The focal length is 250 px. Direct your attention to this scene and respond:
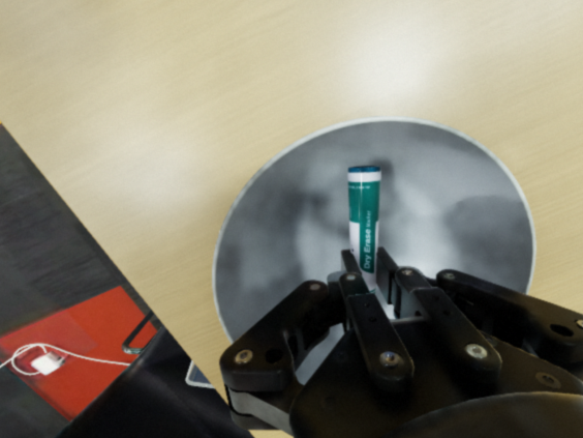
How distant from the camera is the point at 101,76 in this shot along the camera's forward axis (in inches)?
6.95

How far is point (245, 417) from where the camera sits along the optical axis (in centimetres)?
8.0

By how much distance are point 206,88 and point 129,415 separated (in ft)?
2.059

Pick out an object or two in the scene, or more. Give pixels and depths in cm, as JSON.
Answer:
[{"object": "marker", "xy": [370, 196], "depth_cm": 14.0}]

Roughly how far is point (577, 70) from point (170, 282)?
32.3 centimetres

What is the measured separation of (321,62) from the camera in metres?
0.163

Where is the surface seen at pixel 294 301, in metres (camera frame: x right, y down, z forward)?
(0.003, 0.037, 0.107)

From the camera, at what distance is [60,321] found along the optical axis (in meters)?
1.123

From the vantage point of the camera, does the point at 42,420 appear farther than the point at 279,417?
Yes

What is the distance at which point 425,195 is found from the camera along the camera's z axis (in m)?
0.166

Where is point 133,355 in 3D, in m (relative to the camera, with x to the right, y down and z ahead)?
(-0.665, 0.607, 1.152)

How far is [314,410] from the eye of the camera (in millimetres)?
62

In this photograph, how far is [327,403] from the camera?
0.063 m

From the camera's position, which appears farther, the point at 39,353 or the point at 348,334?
the point at 39,353

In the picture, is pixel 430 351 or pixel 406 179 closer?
pixel 430 351

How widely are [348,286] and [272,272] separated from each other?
0.083 m

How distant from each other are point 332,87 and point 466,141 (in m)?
0.092

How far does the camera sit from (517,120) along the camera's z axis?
0.160 metres
